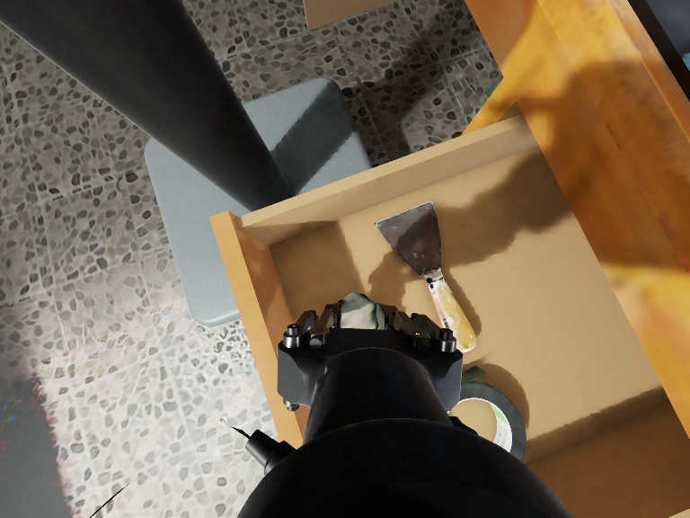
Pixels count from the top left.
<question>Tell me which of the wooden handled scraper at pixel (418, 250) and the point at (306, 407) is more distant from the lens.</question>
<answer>The wooden handled scraper at pixel (418, 250)</answer>
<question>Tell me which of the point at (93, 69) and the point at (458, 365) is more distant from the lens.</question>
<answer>The point at (93, 69)</answer>
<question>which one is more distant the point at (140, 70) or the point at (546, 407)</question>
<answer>The point at (546, 407)</answer>
